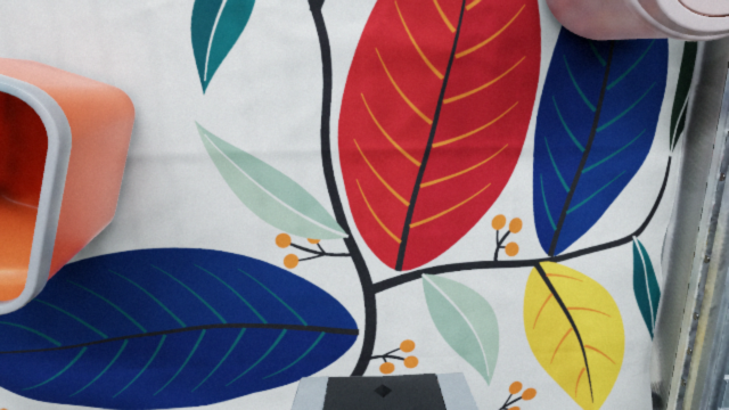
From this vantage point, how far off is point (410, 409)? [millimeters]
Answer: 74 mm from the camera.
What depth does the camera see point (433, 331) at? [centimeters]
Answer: It's 52.2 cm away.
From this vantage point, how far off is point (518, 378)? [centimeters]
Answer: Close to 54.8 cm.
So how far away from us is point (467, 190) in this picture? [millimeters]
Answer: About 480 mm from the camera.
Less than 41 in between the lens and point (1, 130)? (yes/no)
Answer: Yes.
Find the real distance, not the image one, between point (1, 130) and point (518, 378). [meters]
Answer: Somewhere around 0.573 m.
